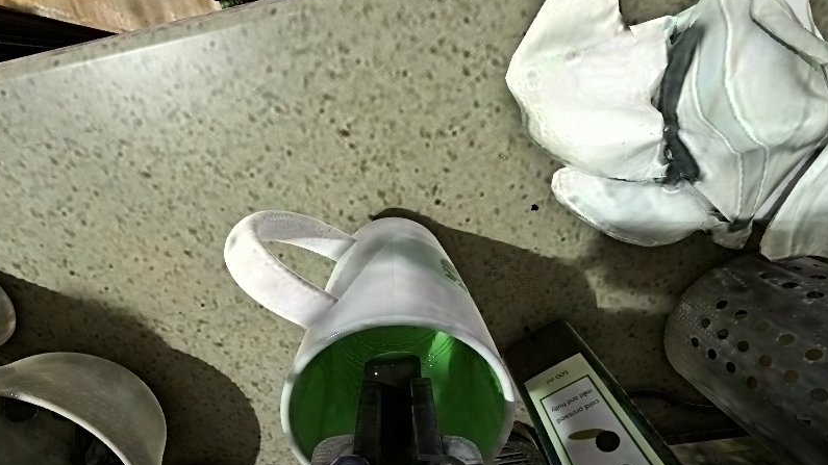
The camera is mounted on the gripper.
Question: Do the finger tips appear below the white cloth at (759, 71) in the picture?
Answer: yes

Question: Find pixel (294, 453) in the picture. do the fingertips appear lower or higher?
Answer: higher

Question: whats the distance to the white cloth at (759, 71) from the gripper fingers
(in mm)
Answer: 235

